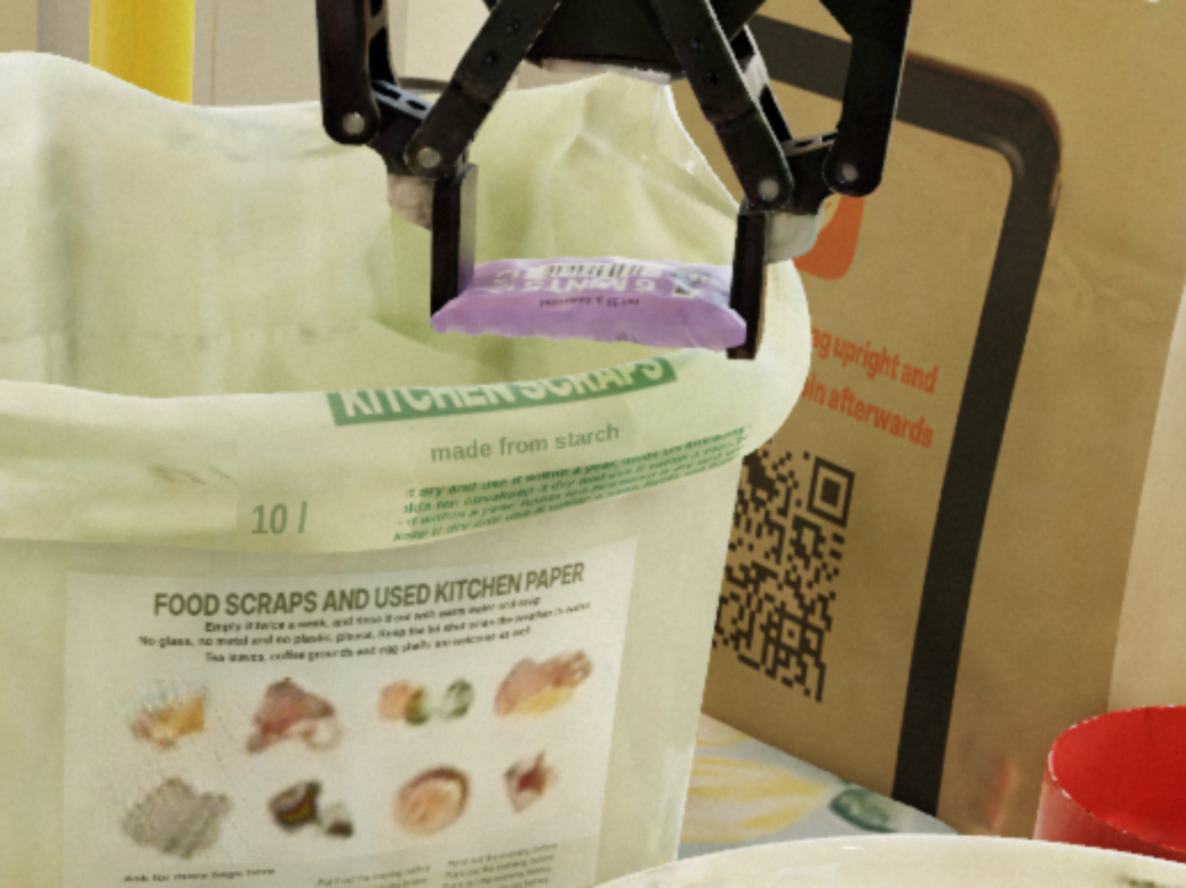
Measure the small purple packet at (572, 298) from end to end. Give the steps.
True size ≈ 6.5 cm
Edge pixels: (462, 291), (727, 308)
Apparent size = √((727 - 462)² + (308 - 291)²) = 266 px
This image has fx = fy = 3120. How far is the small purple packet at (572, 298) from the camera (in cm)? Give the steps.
Distance from the camera = focal length × true size / apparent size = 3120 × 6.5 / 266 = 76.2 cm
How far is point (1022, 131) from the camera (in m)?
1.027
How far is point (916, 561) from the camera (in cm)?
106.8
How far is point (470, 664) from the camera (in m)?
0.852
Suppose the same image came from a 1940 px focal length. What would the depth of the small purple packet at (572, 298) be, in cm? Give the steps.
Distance from the camera = focal length × true size / apparent size = 1940 × 6.5 / 266 = 47.4 cm
